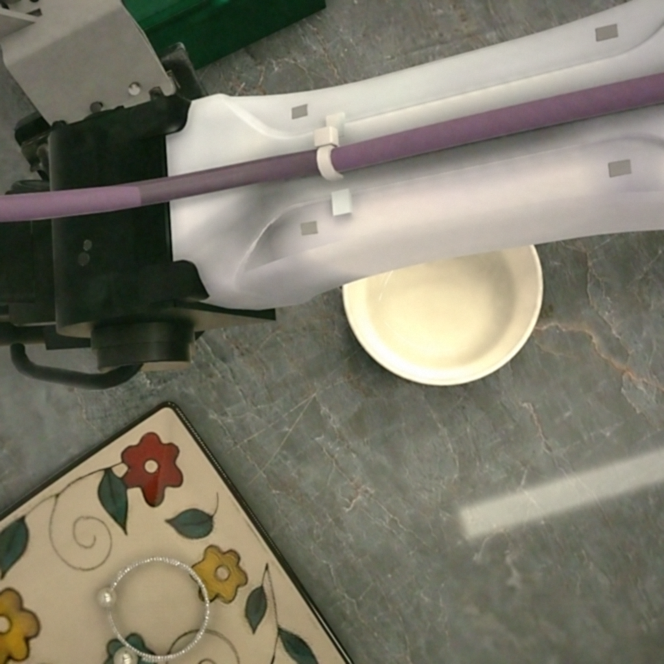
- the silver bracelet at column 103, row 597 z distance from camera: 60.9 cm.
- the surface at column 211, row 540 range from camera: 62.1 cm.
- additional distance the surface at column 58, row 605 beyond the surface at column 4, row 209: 38.1 cm.
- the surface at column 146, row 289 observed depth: 29.3 cm.
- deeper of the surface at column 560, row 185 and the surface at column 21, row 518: The surface at column 21, row 518.
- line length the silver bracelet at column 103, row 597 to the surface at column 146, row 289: 37.3 cm.
